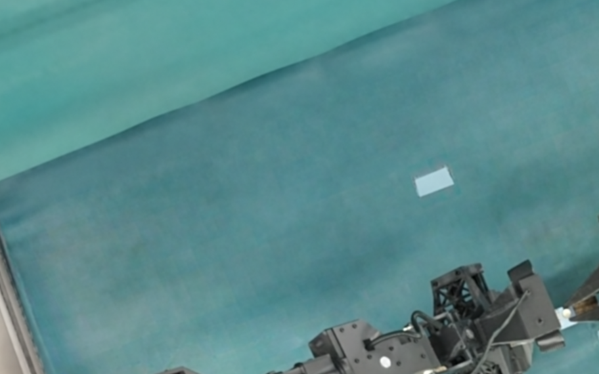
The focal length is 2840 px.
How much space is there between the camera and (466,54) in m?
2.932

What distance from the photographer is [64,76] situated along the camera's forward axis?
2.781 metres

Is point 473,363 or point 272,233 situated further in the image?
point 272,233

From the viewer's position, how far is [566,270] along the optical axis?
2.888m

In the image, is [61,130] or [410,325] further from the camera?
[61,130]

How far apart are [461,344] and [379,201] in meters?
0.265

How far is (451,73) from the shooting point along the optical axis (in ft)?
9.616

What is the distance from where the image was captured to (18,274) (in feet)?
9.642

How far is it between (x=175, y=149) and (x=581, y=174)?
1.378ft

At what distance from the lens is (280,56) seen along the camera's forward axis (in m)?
2.929

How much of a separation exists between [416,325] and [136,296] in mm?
395

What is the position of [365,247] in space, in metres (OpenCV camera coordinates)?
(0.068, 0.062, 2.911)

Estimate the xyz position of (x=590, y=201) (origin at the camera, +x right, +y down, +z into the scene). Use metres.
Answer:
(0.297, 0.015, 2.897)

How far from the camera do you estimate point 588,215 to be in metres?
2.895

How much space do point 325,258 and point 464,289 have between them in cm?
18.7

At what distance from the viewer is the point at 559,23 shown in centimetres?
292.9

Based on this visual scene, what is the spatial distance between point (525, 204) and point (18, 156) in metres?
0.523

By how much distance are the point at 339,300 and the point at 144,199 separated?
0.753 ft

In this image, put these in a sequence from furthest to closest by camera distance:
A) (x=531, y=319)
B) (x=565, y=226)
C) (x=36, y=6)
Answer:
1. (x=565, y=226)
2. (x=531, y=319)
3. (x=36, y=6)

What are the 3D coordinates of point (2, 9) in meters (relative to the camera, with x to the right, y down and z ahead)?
(-0.261, -0.156, 2.495)

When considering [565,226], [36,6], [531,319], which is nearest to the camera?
[36,6]

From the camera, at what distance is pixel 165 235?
115.41 inches
